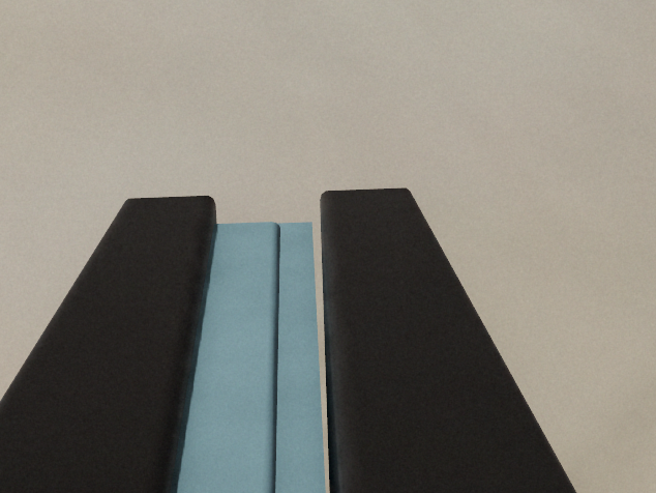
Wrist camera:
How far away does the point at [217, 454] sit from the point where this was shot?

Approx. 0.043 metres

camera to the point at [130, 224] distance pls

Approx. 0.062 metres

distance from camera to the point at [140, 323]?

Approx. 0.051 metres

